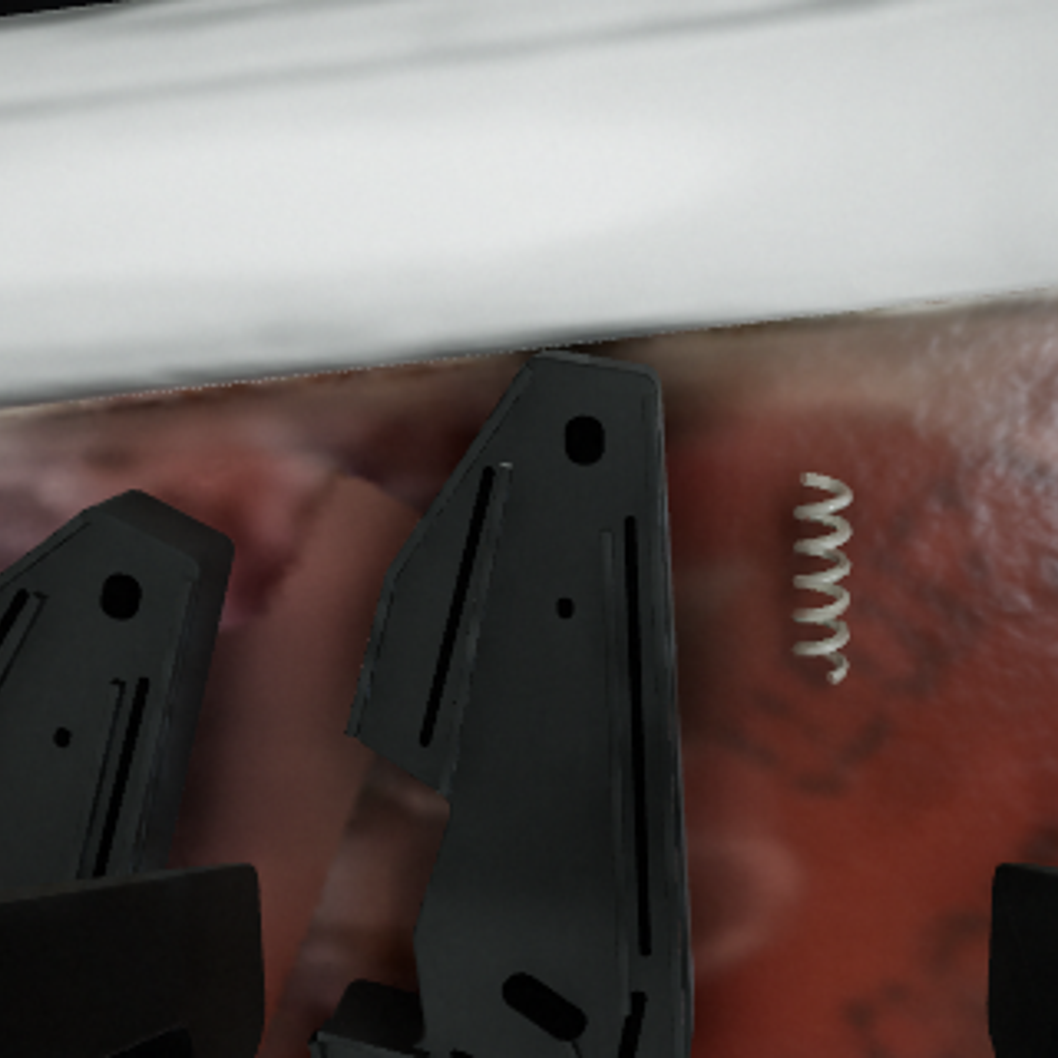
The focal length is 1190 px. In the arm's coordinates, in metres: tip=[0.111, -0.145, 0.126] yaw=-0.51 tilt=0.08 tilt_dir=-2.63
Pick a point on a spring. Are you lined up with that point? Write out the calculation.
Spring: pixel (821, 543)
Where the gripper would land: (648, 758)
Offset right in the image ~ 0.019 m
Offset up in the image ~ 0.023 m
Image right, in the arm's axes = (cos(yaw), sin(yaw)) = (cos(-0.51), sin(-0.51)) = (0.873, -0.488)
Image up, in the arm's axes = (-sin(yaw), cos(yaw)) = (0.488, 0.873)
Move = offset right * image right + offset up * image up = 0.019 * (0.873, -0.488) + 0.023 * (0.488, 0.873) = (0.028, 0.011) m
Goal = tip + move = (0.111, -0.145) + (0.028, 0.011) = (0.139, -0.134) m
Length of the move = sqrt(0.028**2 + 0.011**2) = 0.030 m
Lined up (within 0.02 m)? 0.030 >= 0.02, so no
